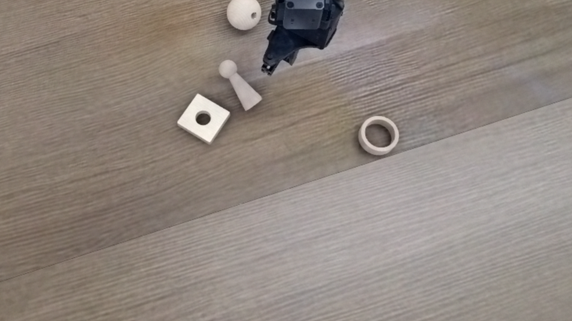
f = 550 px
Q: Hey, how wide's the square tile (mm)?
A: 45 millimetres.
Q: Find the true width of the wooden ring. (Unit: mm)
A: 41 millimetres.
Q: Depth of the wooden ring from the viewer (mm)?
A: 594 millimetres.
Q: Kindly provide the distance between the square tile at (201, 108) and the wooden ball at (245, 13). (Unit: mm)
A: 121 millimetres.
Q: Tell me the distance from the viewpoint to the square tile. (Unit: mm)
A: 626 millimetres.
